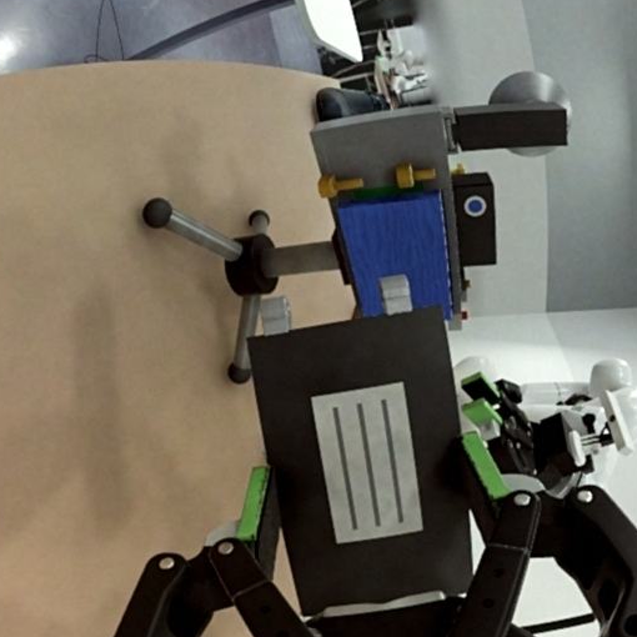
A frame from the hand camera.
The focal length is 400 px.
Q1. Please tell me if, in the camera image, the end effector must shift up or down to be aimed at the flash gun at (538, 113). Tell me briefly.
A1. Up, toward the flash gun at (538, 113).

Q2. gripper has to go right for the flash gun at (538, 113)?
A2. Yes.

Q3. Measured only along the gripper's pointing direction, how far away from the fingertips is the flash gun at (538, 113)? Measure in mm. Tell me briefly.
A3. 71 mm from the fingertips.

